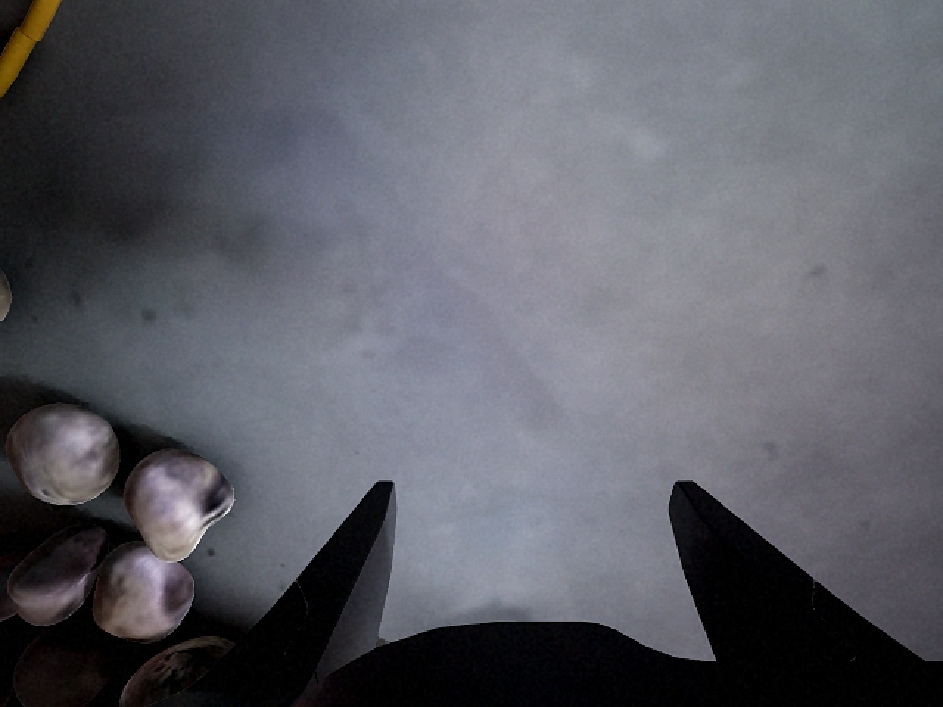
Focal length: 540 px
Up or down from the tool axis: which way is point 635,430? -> Down.
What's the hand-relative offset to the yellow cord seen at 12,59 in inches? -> Left by 6.5 in; up by 3.6 in; forward by 4.1 in.
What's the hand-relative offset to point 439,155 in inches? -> Left by 1.0 in; up by 2.5 in; forward by 3.8 in.
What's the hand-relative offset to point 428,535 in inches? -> Left by 1.3 in; down by 3.5 in; forward by 2.6 in.
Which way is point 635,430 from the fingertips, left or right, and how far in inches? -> Right by 1.9 in.
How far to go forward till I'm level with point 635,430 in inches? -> 2.8 in.
